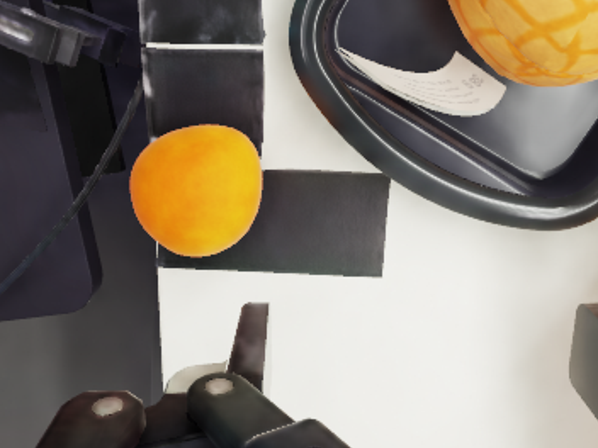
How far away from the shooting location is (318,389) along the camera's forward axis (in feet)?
1.09

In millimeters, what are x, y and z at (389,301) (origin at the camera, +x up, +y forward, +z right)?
(-37, 321, 43)

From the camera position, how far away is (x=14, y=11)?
0.29m

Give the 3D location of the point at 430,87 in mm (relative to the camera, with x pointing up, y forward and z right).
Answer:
(50, 250, 49)

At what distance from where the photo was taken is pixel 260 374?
12.7cm

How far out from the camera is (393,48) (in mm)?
289

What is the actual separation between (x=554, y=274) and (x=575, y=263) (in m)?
0.01

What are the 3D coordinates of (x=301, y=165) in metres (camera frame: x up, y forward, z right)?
(0.026, 0.305, 0.001)

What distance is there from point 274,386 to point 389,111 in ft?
0.49

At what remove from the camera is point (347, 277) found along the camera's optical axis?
31.8 centimetres

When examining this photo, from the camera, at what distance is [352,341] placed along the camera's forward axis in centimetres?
32.7

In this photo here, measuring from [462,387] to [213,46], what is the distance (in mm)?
200

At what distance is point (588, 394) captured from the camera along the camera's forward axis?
0.508 ft

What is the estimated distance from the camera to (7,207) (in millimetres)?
360

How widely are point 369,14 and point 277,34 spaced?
0.04m

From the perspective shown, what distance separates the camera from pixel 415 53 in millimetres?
289
